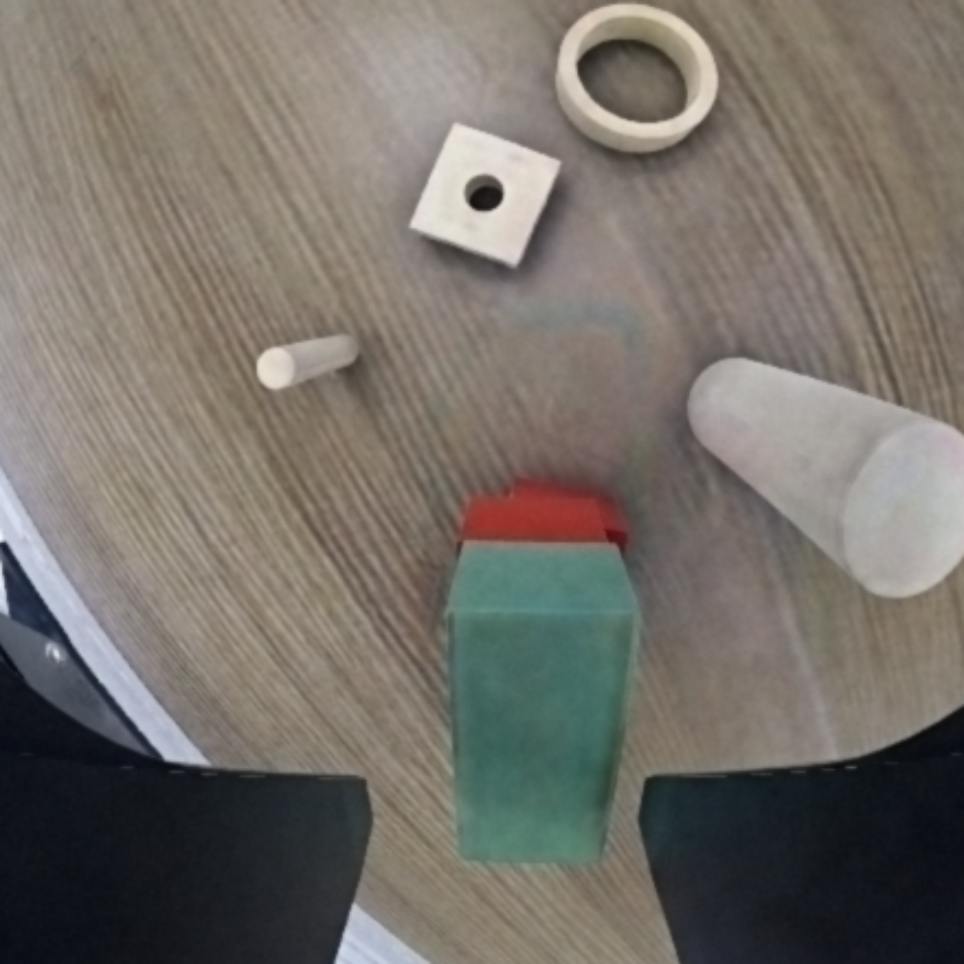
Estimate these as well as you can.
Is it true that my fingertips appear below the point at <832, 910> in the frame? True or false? false
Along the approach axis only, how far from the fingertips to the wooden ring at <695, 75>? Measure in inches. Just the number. 2.8
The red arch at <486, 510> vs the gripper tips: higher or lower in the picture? higher
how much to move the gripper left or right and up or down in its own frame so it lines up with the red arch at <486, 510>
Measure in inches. 0.2 left and 1.6 up
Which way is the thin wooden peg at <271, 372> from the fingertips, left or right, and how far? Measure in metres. 0.048 left
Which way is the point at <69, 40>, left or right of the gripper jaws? left
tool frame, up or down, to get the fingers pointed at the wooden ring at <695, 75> up
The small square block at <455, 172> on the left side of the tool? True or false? true
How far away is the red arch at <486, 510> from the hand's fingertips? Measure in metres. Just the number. 0.062
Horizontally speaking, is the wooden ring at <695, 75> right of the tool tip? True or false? true
